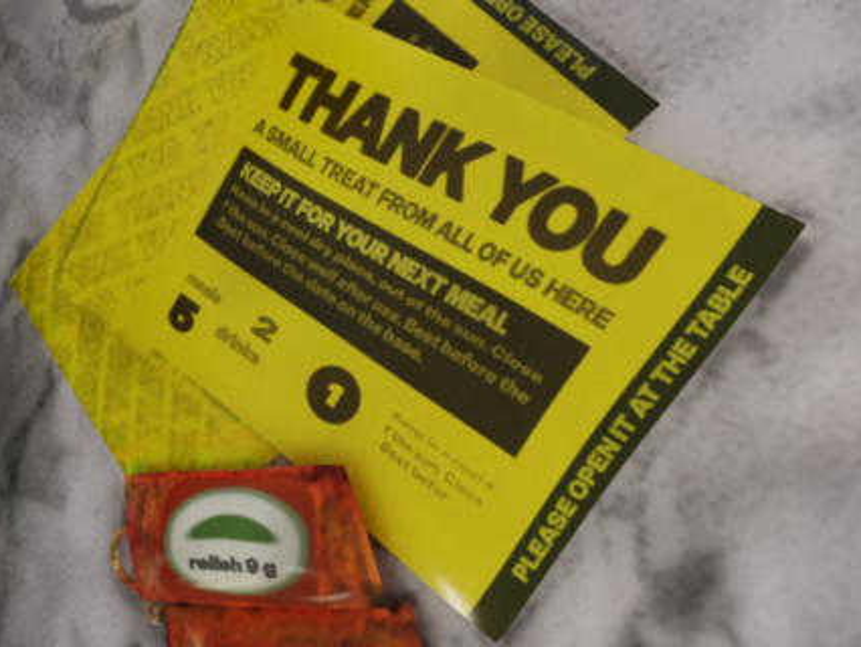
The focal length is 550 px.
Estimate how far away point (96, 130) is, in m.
0.167
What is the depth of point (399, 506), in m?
0.122
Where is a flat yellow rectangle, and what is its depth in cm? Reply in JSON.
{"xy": [138, 431], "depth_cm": 15.0}
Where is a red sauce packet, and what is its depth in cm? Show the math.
Pixel: (285, 514)
Edges: (255, 469), (255, 606)
Span in pixels = 606 - 469 = 137 px
Actual span ~ 3.1 cm
Distance = focal length * actual span / span in pixels = 550 * 3.1 / 137 = 12.4 cm
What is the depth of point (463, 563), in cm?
11.6
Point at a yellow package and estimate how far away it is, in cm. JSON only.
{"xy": [435, 373], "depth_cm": 12.1}
